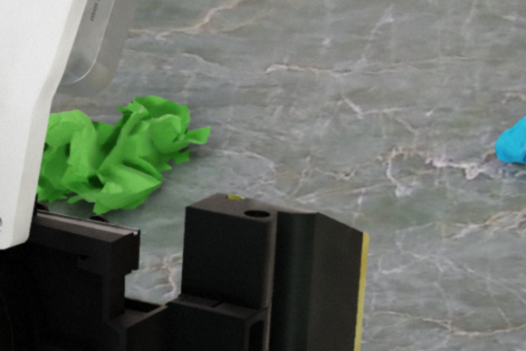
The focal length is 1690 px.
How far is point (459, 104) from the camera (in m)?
0.619
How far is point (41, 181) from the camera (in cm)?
60.6
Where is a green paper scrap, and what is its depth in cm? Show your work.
Pixel: (114, 156)
Endpoints: (117, 121), (130, 209)
Size in the image = sqrt((130 - 117)^2 + (209 - 121)^2) = 89 px
True size: about 3.1 cm
Depth = focal length * true size / size in the image = 1690 * 3.1 / 89 = 58.9 cm
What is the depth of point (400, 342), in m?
0.520
